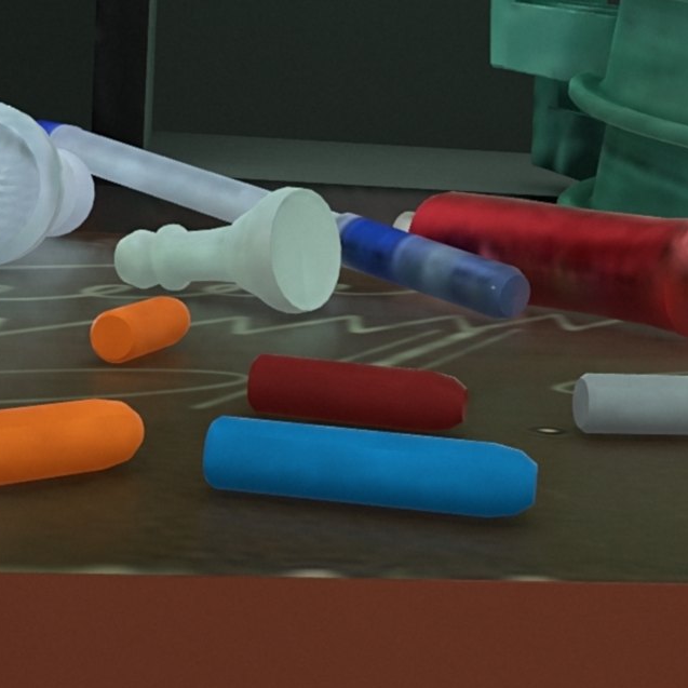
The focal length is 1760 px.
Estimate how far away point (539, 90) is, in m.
0.409
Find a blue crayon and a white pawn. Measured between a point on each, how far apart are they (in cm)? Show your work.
Blue crayon: pixel (337, 468), depth ≈ 15.8 cm
White pawn: pixel (274, 251), depth ≈ 26.6 cm
Offset in the image plane ≈ 2.6 cm
Depth offset = 26.6 − 15.8 = 10.8 cm
Distance = √(offset in the image plane² + depth offset²) = √(2.6² + 10.8²) = 11.1 cm
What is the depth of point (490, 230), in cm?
29.3
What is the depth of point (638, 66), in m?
0.324
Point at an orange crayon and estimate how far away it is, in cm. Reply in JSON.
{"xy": [52, 435], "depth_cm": 15.9}
